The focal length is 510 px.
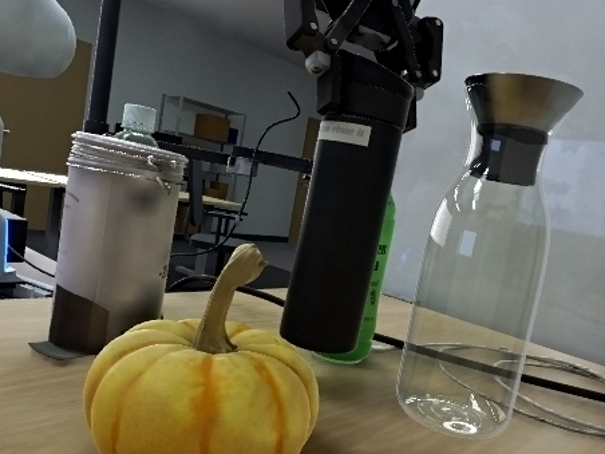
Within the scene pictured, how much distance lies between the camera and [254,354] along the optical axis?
10.69 inches

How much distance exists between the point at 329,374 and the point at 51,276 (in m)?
0.729

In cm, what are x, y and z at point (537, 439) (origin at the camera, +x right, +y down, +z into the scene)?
(18.1, 16.4, 38.2)

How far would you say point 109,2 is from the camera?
0.959 meters

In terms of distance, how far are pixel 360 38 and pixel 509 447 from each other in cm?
32.7

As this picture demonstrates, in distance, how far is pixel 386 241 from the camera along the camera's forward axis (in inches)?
18.84

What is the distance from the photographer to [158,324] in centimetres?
29.6

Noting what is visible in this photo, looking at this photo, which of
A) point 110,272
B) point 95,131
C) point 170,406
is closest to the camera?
point 170,406

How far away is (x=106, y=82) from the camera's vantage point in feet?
3.198

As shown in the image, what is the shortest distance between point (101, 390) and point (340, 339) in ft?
0.616

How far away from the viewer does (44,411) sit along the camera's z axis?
0.310 m

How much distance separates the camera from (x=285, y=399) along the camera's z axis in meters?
0.251

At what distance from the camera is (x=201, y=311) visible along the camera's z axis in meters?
0.586

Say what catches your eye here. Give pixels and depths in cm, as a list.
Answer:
- glass carafe [462,247]: 35.1 cm
- yellow pumpkin [181,385]: 23.2 cm
- black cable [560,389]: 48.7 cm
- metallic flared collar [538,89]: 33.6 cm
- white canister [113,200]: 40.0 cm

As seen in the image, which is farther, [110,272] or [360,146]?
[110,272]

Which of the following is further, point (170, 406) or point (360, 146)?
point (360, 146)

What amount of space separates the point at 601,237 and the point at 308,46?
1.705 ft

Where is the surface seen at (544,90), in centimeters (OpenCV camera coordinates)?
(15.9, -8.9, 33.6)
